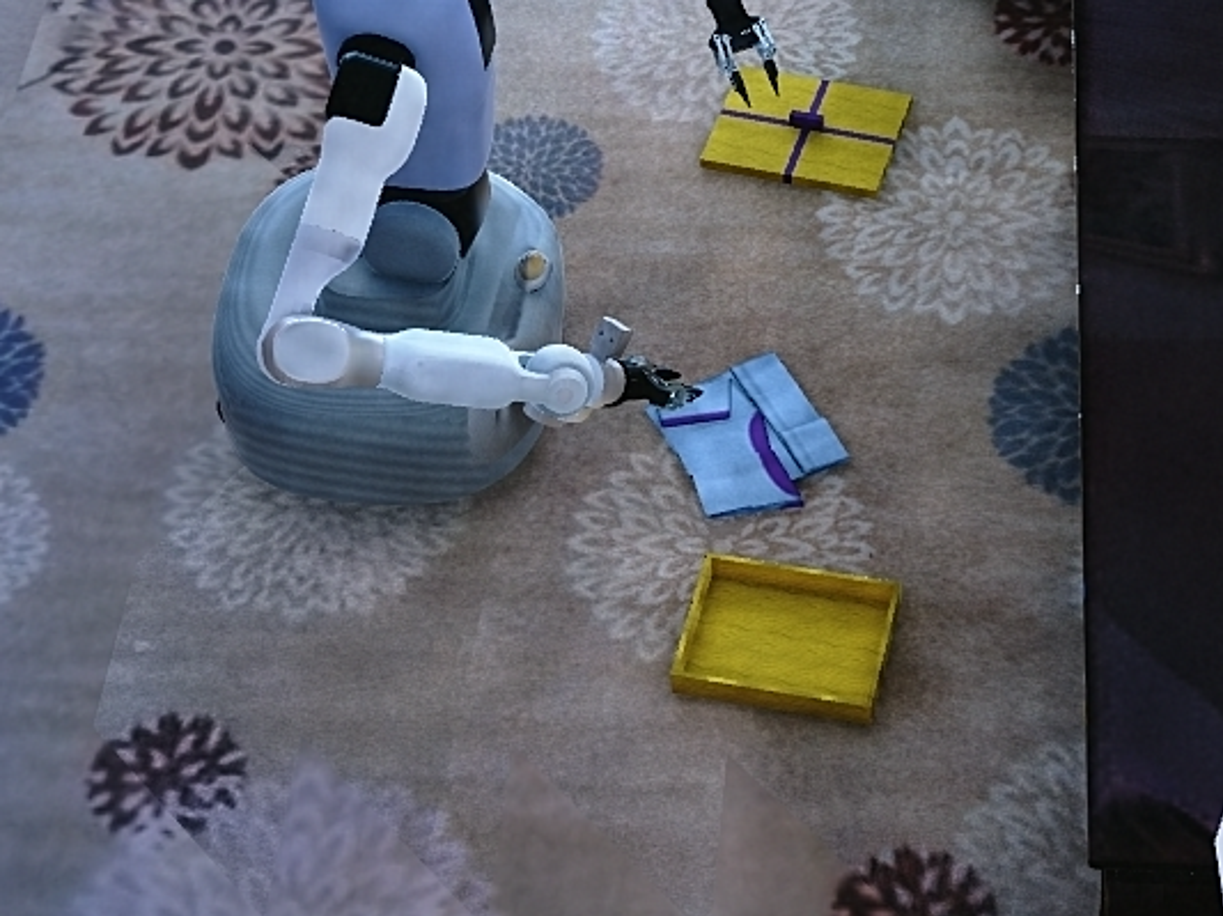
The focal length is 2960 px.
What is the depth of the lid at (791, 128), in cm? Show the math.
Physical size: about 30.3 cm
Edges: (718, 115), (894, 147)
Size in pixels = sqrt((894 - 718)^2 + (147 - 115)^2) = 179 px
Distance = focal length * physical size / size in pixels = 2960 * 30.3 / 179 = 501.1 cm
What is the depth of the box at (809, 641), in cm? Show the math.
Physical size: about 29.2 cm
Edges: (686, 621), (887, 654)
Size in pixels = sqrt((887 - 686)^2 + (654 - 621)^2) = 204 px
Distance = focal length * physical size / size in pixels = 2960 * 29.2 / 204 = 423.7 cm
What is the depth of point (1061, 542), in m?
4.337
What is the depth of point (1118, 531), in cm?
368.9
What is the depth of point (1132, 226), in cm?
403.8
